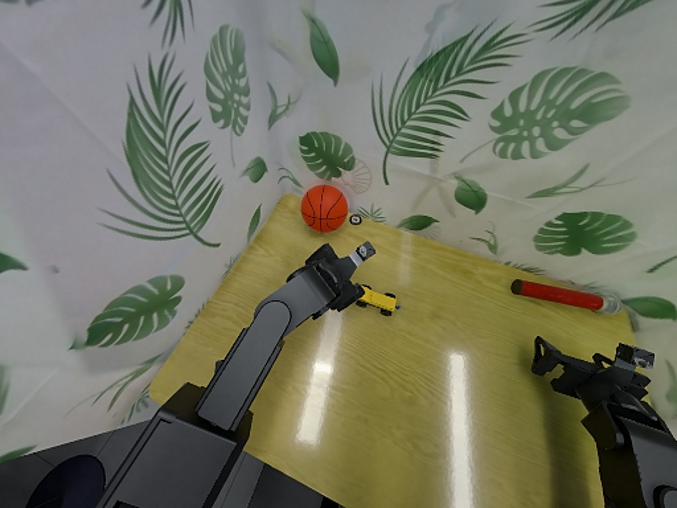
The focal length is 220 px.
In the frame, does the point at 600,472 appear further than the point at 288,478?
No

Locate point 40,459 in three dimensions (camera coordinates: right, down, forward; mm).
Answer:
(-1300, 896, 937)

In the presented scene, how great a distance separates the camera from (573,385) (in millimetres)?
383

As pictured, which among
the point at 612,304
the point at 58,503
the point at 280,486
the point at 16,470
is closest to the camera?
the point at 612,304

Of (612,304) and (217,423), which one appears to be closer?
(217,423)

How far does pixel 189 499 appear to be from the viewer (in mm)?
220

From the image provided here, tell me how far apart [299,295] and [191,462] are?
0.666 ft

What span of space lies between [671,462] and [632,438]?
1.45 inches

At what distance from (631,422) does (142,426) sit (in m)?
1.601

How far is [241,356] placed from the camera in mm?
259

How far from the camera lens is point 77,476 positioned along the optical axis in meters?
0.897

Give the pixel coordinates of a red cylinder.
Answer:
(553, 294)

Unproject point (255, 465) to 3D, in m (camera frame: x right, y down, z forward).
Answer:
(-0.366, 0.933, 0.952)

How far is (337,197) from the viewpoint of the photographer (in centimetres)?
54.5

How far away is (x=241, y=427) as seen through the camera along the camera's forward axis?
26.6cm

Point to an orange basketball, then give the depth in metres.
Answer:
[315,212], 0.537 metres

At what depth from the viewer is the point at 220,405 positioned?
0.801 feet

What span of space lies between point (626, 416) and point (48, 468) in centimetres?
191.0

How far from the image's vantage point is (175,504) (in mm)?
216
